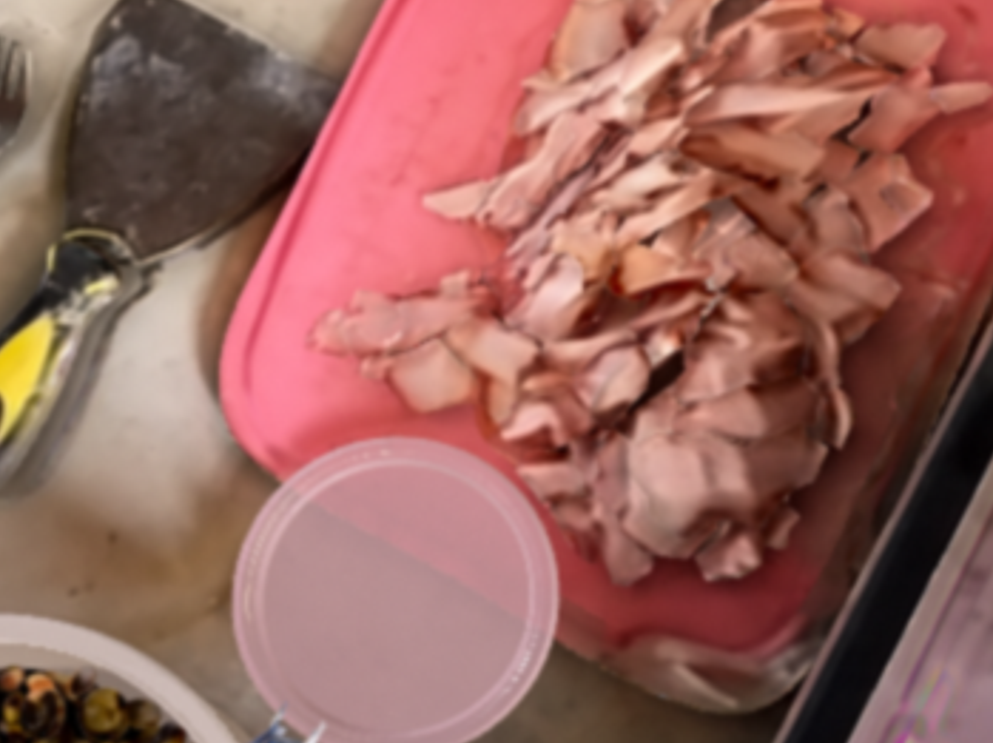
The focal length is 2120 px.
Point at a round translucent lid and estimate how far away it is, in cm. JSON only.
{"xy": [365, 599], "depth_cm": 77.5}
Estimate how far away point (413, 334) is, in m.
0.799
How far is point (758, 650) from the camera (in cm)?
75.3
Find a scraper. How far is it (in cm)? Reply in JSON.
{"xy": [189, 135], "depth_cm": 84.1}
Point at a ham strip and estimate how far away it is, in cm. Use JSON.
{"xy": [911, 95], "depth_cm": 79.8}
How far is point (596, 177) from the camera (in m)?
0.798
